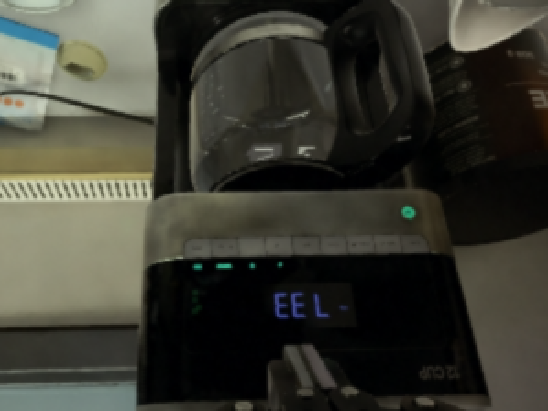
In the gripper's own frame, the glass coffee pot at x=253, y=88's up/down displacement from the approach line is 5.3 inches up.
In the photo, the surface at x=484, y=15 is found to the right of the gripper.
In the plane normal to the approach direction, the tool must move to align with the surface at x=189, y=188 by 2.1 inches left and 2.4 inches up.
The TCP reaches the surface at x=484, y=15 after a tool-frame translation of 4.1 inches right, 6.0 inches up and 3.3 inches forward.
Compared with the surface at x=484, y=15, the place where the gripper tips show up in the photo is lower.
